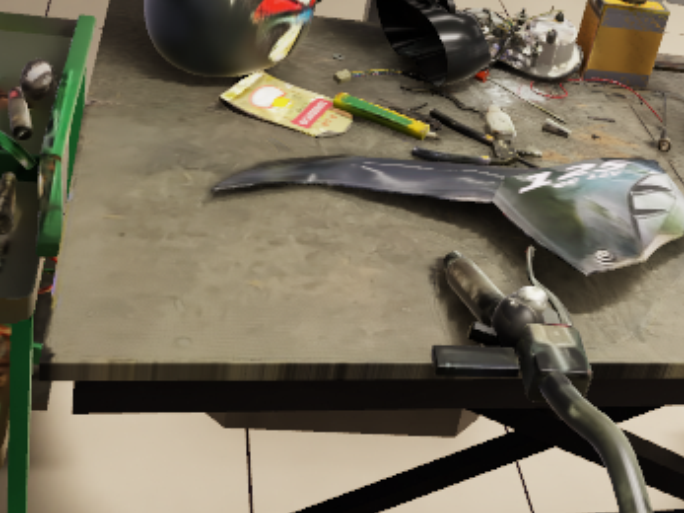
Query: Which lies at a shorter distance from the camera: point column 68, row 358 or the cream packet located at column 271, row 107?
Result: point column 68, row 358
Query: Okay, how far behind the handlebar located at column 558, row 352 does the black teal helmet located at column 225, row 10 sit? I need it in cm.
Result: 39 cm
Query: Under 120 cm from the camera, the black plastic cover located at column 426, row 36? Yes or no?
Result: no
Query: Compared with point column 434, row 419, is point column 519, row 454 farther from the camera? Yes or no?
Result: no
